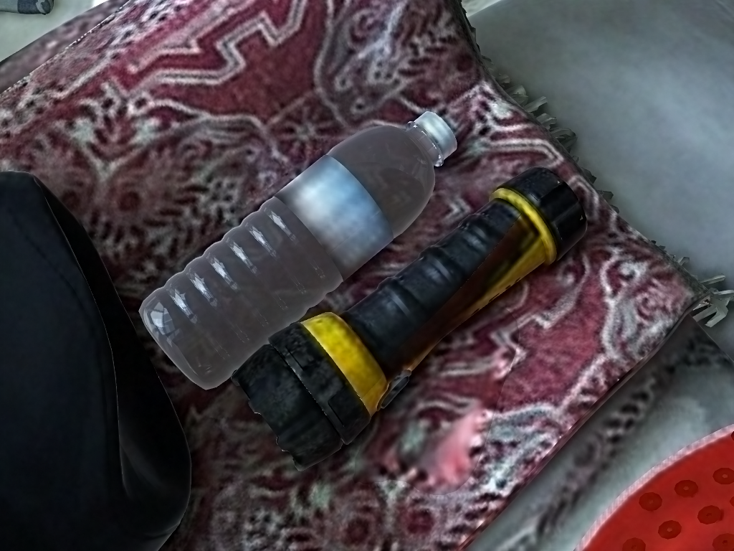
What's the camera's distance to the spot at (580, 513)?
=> 0.395 metres
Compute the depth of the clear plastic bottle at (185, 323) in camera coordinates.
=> 0.394 metres
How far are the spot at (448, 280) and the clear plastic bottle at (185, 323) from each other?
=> 0.135 metres
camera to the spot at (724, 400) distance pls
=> 0.429 metres
